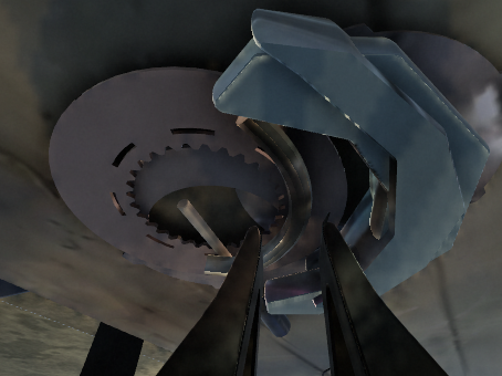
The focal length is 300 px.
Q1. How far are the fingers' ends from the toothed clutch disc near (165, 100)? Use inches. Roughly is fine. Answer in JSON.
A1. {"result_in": 2}

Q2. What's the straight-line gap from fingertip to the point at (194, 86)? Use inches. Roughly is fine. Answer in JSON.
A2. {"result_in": 2}

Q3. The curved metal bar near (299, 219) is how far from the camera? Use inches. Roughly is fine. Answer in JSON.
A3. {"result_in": 4}

